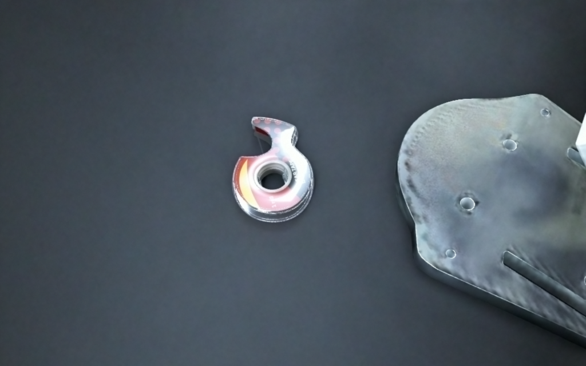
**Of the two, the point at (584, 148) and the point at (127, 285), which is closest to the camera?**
The point at (584, 148)

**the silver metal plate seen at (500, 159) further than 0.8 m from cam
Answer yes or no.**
No

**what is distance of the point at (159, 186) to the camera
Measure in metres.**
0.433 m

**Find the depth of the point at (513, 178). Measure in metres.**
0.412 m

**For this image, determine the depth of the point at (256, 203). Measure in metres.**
0.404 m

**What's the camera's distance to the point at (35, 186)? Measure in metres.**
0.435 m

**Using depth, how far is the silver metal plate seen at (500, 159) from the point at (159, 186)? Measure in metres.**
0.278 m

